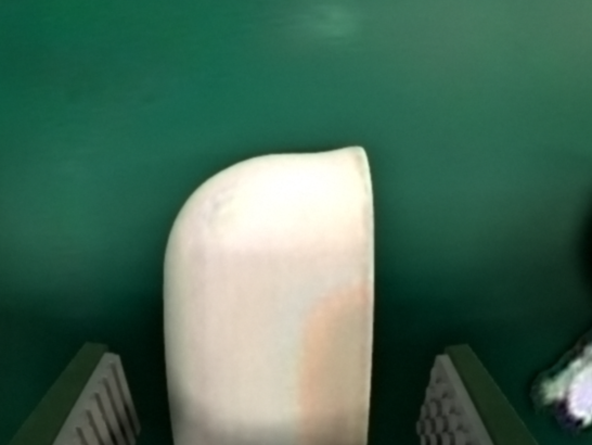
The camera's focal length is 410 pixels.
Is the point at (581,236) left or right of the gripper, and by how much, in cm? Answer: right by 9.0 cm
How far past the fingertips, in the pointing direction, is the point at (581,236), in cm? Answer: approximately 3.0 cm
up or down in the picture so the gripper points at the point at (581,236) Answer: up
